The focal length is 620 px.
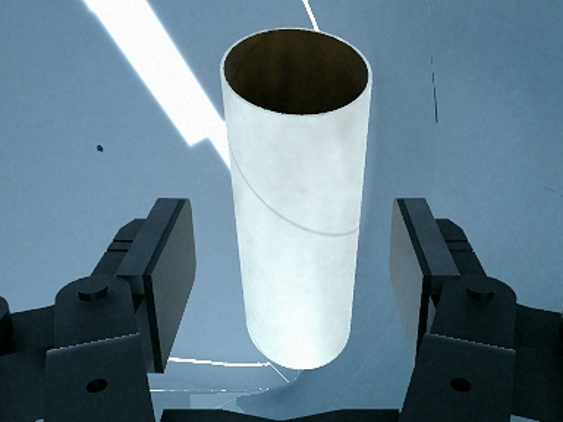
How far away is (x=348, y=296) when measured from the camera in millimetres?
207

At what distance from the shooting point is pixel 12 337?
0.337ft

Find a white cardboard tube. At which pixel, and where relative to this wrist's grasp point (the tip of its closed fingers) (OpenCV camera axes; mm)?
[298,78], offset (3, -48, 44)

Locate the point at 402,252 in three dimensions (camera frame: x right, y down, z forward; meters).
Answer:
(0.026, 0.009, 0.132)

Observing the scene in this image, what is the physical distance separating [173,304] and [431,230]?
0.06 metres

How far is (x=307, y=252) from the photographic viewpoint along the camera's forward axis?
7.05 inches

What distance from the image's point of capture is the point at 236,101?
0.506 feet

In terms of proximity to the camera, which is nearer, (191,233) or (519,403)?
(519,403)

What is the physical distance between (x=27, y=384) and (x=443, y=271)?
0.07m

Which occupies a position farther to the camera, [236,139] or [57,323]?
[236,139]

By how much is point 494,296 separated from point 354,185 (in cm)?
7.4

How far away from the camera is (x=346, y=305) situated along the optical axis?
8.25 inches

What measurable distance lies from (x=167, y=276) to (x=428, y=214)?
0.06m

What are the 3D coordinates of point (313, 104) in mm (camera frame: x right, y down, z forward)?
(10, -33, 194)

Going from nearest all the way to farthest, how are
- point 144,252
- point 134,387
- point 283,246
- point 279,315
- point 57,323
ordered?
point 134,387, point 57,323, point 144,252, point 283,246, point 279,315

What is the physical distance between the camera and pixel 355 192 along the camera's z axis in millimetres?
174

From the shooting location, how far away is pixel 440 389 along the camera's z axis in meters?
0.07

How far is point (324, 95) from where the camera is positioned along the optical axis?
0.622 feet
